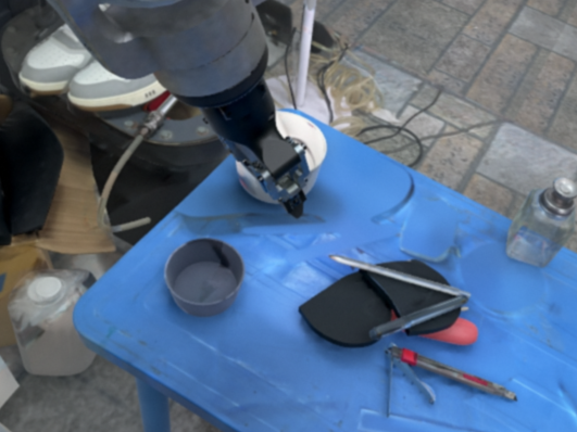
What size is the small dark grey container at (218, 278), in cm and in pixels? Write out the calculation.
Physical size ≈ 8.0 cm
Edge pixels: (171, 293), (242, 258)
Size in the image = √((242 − 171)² + (293 − 258)²) = 79 px
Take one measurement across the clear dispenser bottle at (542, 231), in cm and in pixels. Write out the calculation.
Physical size ≈ 6.9 cm
Edge pixels: (515, 217), (565, 243)
Size in the image = √((565 − 515)² + (243 − 217)²) = 56 px
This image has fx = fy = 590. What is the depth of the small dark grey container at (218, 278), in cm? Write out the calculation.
Depth = focal length × physical size / size in the image = 590 × 8.0 / 79 = 59.7 cm
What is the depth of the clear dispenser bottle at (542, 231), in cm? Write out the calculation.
Depth = focal length × physical size / size in the image = 590 × 6.9 / 56 = 72.7 cm
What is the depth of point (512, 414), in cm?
59.4
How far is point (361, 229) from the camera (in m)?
0.711
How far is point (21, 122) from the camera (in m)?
0.912
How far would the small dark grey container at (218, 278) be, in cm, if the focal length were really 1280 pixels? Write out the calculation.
Depth = focal length × physical size / size in the image = 1280 × 8.0 / 79 = 129.6 cm
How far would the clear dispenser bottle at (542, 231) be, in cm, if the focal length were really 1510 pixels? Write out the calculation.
Depth = focal length × physical size / size in the image = 1510 × 6.9 / 56 = 186.1 cm
